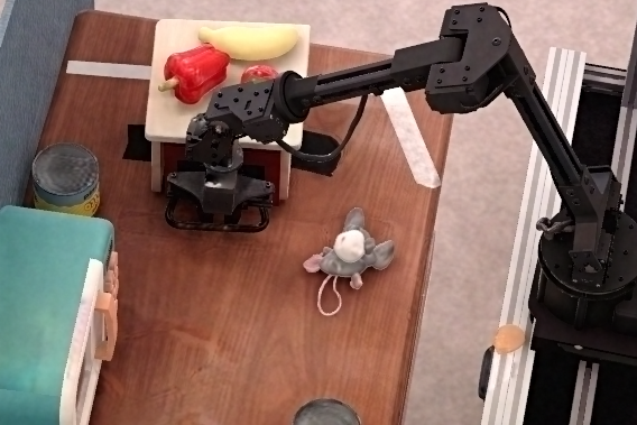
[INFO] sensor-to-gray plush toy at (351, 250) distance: 2.9 metres
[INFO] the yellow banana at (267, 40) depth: 3.0 metres
